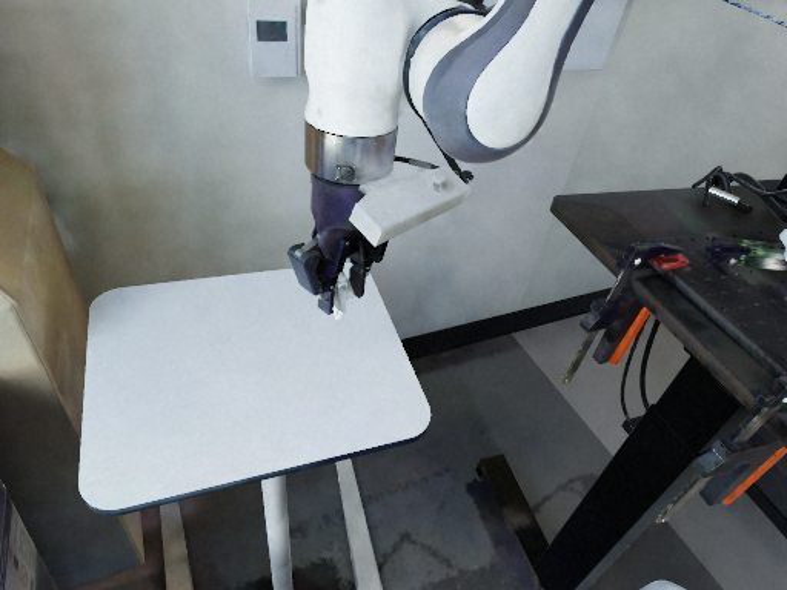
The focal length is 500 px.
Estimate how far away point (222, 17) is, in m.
0.768
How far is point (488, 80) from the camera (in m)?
0.358
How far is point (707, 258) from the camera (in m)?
0.643
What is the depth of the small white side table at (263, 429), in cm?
57.5
